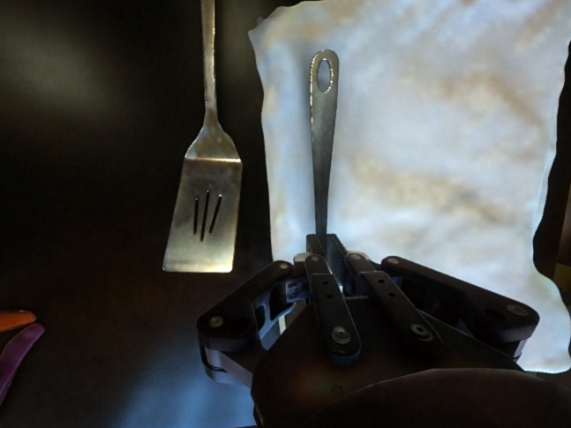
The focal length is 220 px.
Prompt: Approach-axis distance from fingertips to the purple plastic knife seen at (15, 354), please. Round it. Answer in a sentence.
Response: The axial distance from the jaws to the purple plastic knife seen at (15, 354) is 1 in.

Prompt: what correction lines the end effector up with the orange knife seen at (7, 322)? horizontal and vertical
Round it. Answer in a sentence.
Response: The sideways and vertical offset from the gripper's axis to the orange knife seen at (7, 322) is 12 in to the left and 4 in down.

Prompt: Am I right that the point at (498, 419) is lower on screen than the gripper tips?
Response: Yes.

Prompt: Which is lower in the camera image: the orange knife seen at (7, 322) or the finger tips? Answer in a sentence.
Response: In the camera image, the orange knife seen at (7, 322) appears lower than the finger tips.

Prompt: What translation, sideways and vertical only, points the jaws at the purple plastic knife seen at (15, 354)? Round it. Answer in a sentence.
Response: In the plane perpendicular to the gripper's axis, the tool must move to align with the purple plastic knife seen at (15, 354) by 13 in to the left and 6 in down.

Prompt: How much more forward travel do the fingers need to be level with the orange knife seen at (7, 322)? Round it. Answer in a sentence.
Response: Along the tool axis, the orange knife seen at (7, 322) sits beyond the tool tip by 1 in.

